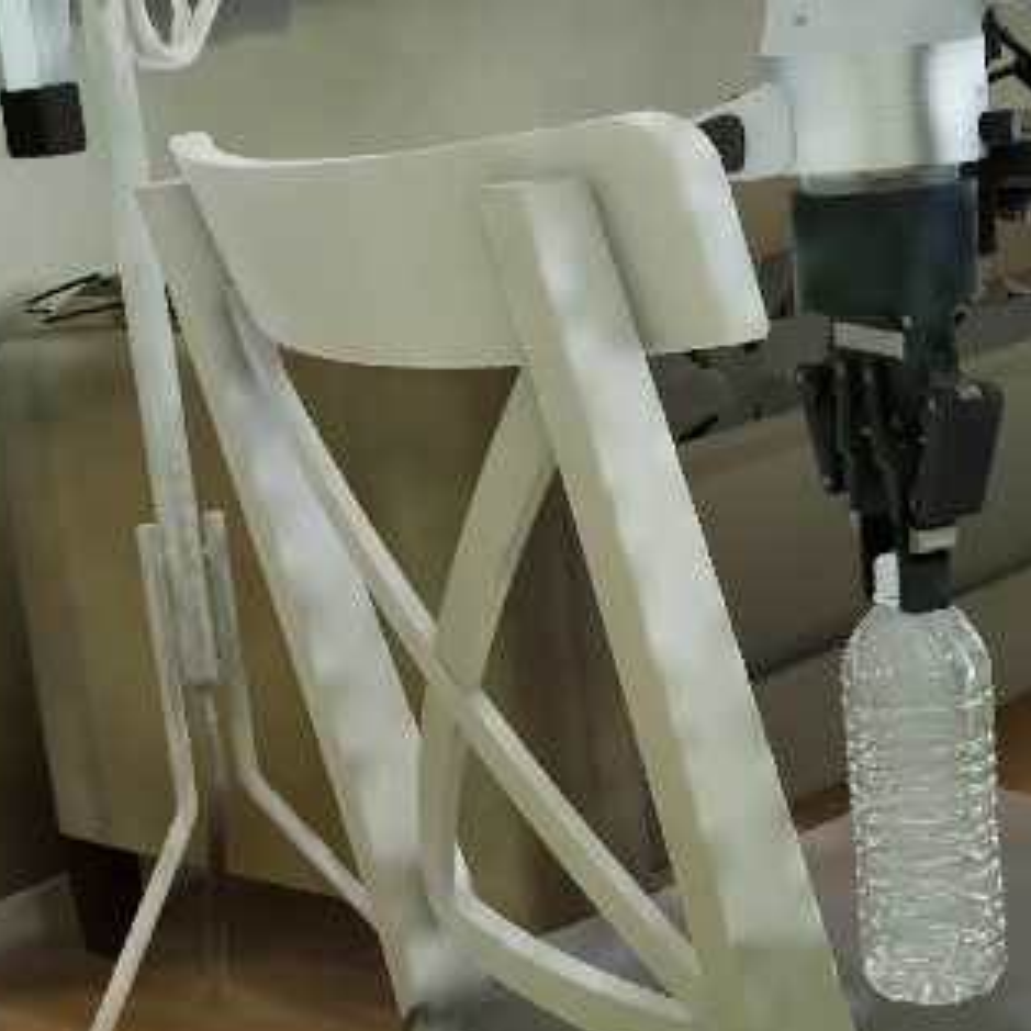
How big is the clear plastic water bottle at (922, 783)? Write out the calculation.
Actual span ≈ 16.8 cm
Opposite edges: (913, 616), (934, 1004)
Span in the image = √((934 - 913)² + (1004 - 616)²) = 389 px
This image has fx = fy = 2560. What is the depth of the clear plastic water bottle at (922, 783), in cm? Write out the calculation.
Depth = focal length × actual span / span in the image = 2560 × 16.8 / 389 = 110.6 cm
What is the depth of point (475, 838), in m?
2.365
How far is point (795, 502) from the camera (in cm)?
256.2
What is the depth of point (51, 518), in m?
2.680
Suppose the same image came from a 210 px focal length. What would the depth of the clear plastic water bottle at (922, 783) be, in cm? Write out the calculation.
Depth = focal length × actual span / span in the image = 210 × 16.8 / 389 = 9.1 cm
